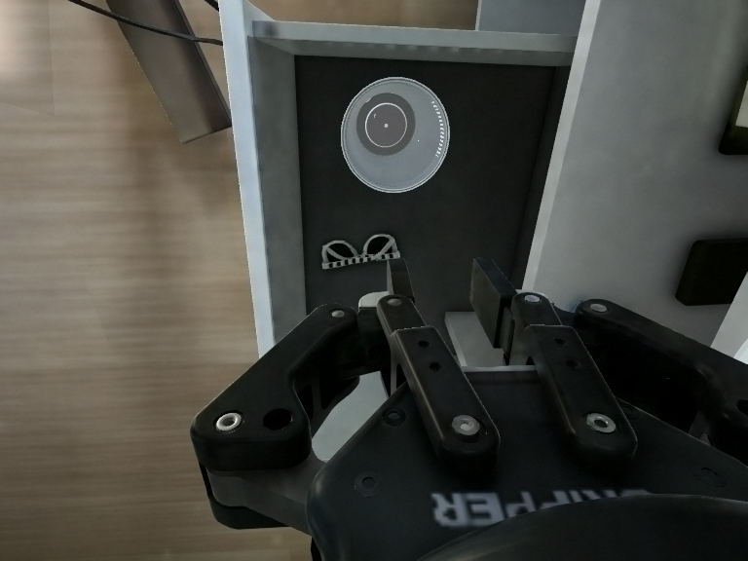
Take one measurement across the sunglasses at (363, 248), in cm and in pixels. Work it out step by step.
Physical size ≈ 11.5 cm
Edge pixels: (322, 255), (396, 244)
Size in the image = √((396 - 322)² + (255 - 244)²) = 75 px
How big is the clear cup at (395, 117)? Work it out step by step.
Physical size ≈ 11.6 cm
Edge pixels: (395, 77), (395, 192)
Size in the image = 192 - 77 = 115 px
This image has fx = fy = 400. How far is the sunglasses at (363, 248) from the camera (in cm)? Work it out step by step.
Depth = focal length · physical size / size in the image = 400 · 11.5 / 75 = 61.3 cm
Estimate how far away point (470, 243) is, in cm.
62.8
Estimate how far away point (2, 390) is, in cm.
88.2
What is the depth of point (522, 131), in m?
0.555
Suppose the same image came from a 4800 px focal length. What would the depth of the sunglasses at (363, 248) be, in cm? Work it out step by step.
Depth = focal length · physical size / size in the image = 4800 · 11.5 / 75 = 736.0 cm
